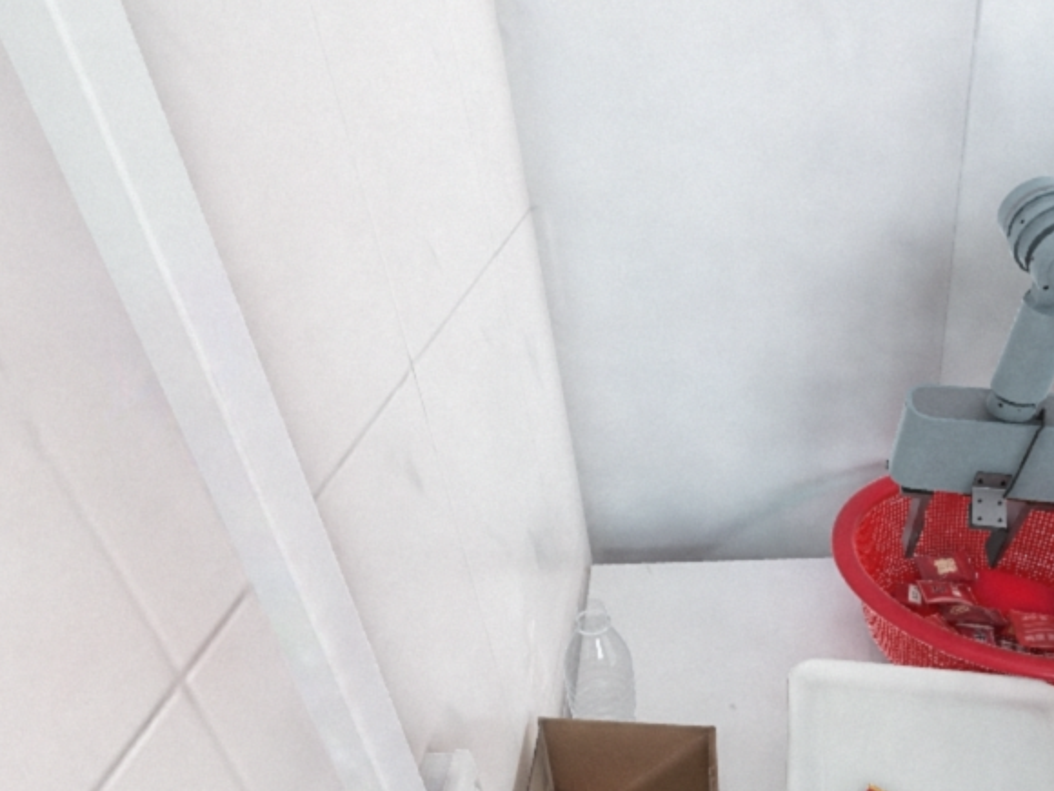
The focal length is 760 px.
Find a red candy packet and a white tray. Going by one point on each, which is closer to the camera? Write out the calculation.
Red candy packet: pixel (944, 566), depth ≈ 89.0 cm
White tray: pixel (1029, 739), depth ≈ 58.9 cm
Depths: 58.9 < 89.0
Closer to the camera: white tray
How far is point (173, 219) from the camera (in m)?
0.227
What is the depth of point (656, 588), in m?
0.955
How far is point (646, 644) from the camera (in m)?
0.871
